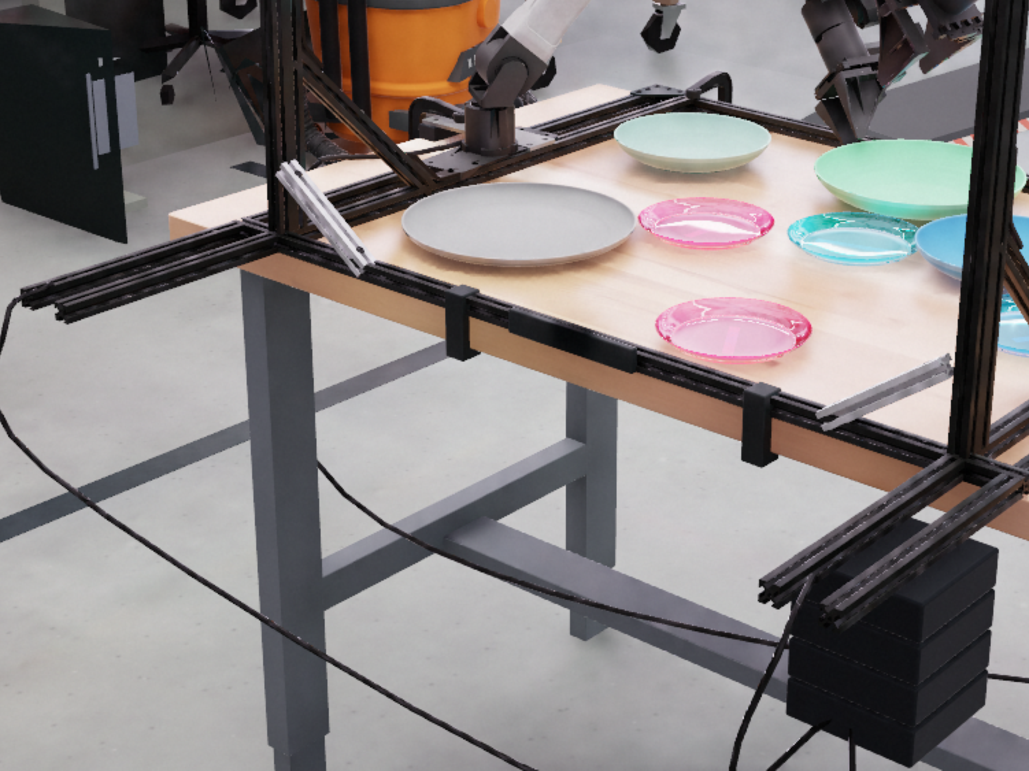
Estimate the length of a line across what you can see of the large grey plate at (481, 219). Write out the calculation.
Physical span: about 26.4 cm
Edge pixels: (401, 224), (635, 224)
Span in pixels = 635 - 401 = 234 px
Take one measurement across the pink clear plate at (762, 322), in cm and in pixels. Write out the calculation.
Physical span: about 15.6 cm
Edge pixels: (656, 330), (812, 330)
Span in pixels = 812 - 656 = 156 px
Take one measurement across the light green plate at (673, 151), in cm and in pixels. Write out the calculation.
Physical span: about 19.2 cm
Edge pixels: (618, 143), (769, 143)
Span in pixels = 769 - 618 = 151 px
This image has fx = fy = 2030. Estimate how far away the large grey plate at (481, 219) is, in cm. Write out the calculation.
Distance from the camera = focal length * physical span / span in pixels = 2030 * 26.4 / 234 = 229.0 cm
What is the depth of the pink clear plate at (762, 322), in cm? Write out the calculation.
Distance from the camera = focal length * physical span / span in pixels = 2030 * 15.6 / 156 = 203.0 cm
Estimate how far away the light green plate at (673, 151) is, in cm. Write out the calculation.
Distance from the camera = focal length * physical span / span in pixels = 2030 * 19.2 / 151 = 258.1 cm
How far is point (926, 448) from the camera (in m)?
1.767
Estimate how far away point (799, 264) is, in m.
2.241
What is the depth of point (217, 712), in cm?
286.7
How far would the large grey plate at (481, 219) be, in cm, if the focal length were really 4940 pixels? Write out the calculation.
Distance from the camera = focal length * physical span / span in pixels = 4940 * 26.4 / 234 = 557.3 cm
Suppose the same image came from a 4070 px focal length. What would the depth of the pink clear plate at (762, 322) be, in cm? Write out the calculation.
Distance from the camera = focal length * physical span / span in pixels = 4070 * 15.6 / 156 = 407.0 cm
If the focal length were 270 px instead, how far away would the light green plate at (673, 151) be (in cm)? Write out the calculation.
Distance from the camera = focal length * physical span / span in pixels = 270 * 19.2 / 151 = 34.3 cm
